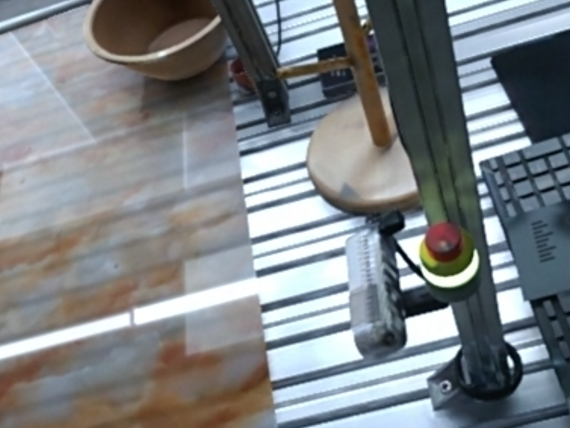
how far away is pixel (x=0, y=360) from the camera in this shot Answer: About 0.756 meters.
From this vantage point, how far off is pixel (x=490, y=109)? Answer: About 0.753 meters.
Which of these is closer to the viewer: pixel (x=27, y=32) or pixel (x=153, y=347)? Answer: Pixel (x=153, y=347).
Give the depth of pixel (x=374, y=316) relative to the camera. Answer: About 0.435 meters.
